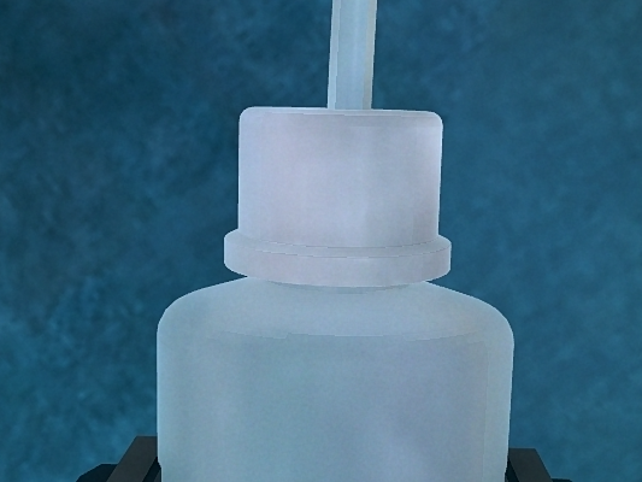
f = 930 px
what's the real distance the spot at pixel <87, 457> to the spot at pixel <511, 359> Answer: 10.1 inches
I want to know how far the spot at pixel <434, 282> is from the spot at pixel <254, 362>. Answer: 8.8 inches
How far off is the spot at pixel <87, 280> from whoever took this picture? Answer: 13.5 inches
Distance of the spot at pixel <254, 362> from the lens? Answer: 4.8 inches
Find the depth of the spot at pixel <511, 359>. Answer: 5.3 inches
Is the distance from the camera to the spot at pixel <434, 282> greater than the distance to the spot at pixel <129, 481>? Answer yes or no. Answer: yes
